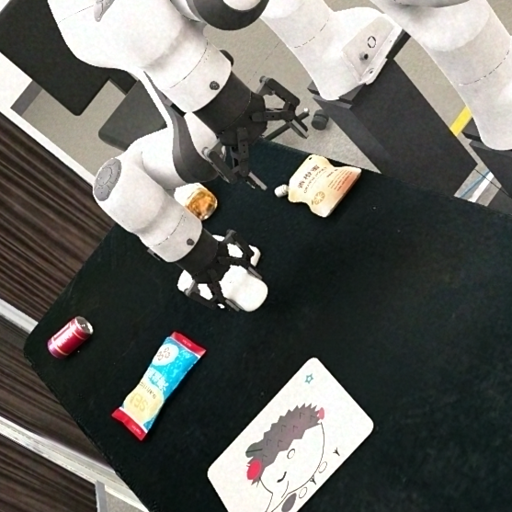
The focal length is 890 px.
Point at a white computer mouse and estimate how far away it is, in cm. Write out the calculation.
Pixel: (241, 291)
Opposite edges: (236, 305), (256, 277)
Size in pixels = √((256 - 236)² + (305 - 277)²) = 34 px
Actual size ≈ 5.9 cm
Distance from the camera = focal length · actual size / size in pixels = 890 · 5.9 / 34 = 154.4 cm
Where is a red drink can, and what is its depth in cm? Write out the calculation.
Pixel: (62, 341)
Opposite edges: (51, 353), (88, 321)
Size in pixels = √((88 - 51)² + (353 - 321)²) = 49 px
Actual size ≈ 10.3 cm
Distance from the camera = focal length · actual size / size in pixels = 890 · 10.3 / 49 = 187.1 cm
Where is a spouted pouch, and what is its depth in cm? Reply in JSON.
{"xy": [328, 193], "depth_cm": 162.3}
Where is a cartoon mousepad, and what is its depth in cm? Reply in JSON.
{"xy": [275, 447], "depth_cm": 137.8}
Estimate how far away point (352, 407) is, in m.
1.322
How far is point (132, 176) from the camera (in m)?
1.358
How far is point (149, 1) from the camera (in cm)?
104.4
